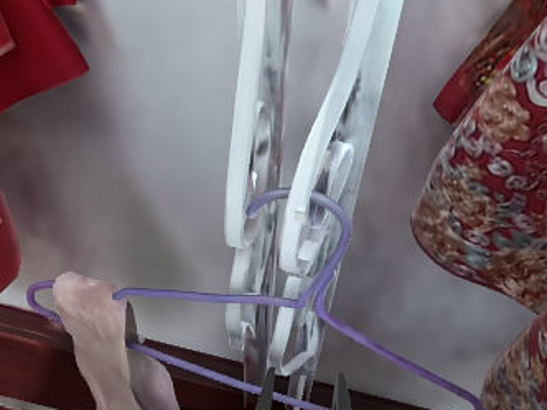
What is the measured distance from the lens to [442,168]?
62.0 cm

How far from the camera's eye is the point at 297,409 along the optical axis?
755mm

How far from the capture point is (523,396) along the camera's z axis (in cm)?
55.3

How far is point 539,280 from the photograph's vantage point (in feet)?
2.19

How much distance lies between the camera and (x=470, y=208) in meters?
0.62

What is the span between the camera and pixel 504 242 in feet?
2.10

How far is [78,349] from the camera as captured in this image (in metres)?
0.56
